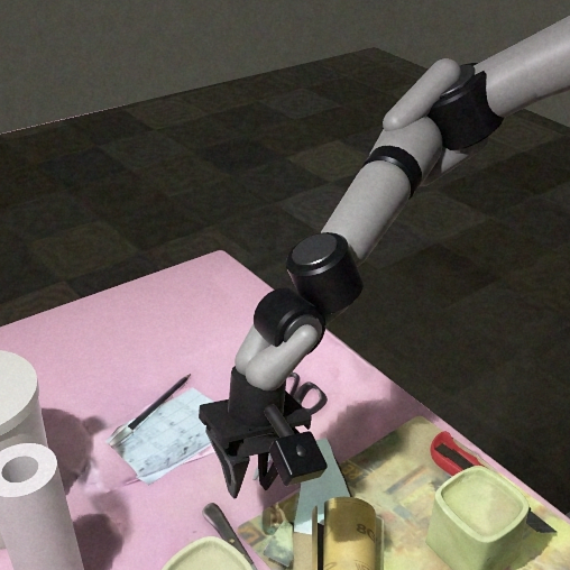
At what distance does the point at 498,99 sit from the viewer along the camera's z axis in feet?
2.797

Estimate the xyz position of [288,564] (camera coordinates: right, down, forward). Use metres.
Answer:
(0.005, 0.322, 0.865)

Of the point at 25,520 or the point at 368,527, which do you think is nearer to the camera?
the point at 25,520

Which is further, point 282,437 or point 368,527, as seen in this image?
point 368,527

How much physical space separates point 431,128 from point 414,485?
450 millimetres

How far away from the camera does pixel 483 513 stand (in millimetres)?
836

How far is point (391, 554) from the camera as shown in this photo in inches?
35.10

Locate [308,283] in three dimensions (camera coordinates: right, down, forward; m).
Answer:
(0.022, -0.001, 0.729)

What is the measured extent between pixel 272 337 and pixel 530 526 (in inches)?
17.55

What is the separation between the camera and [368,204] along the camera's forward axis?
781mm

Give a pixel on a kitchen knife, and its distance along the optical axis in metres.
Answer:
(209, 509), 0.934 metres

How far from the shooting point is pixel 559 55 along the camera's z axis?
0.821 meters

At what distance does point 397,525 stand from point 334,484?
97 millimetres

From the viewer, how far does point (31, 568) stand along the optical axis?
757mm

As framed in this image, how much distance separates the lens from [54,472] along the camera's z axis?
720 mm

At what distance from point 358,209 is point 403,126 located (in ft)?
0.436

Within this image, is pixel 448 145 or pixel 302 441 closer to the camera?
pixel 302 441

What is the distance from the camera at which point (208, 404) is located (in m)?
0.787
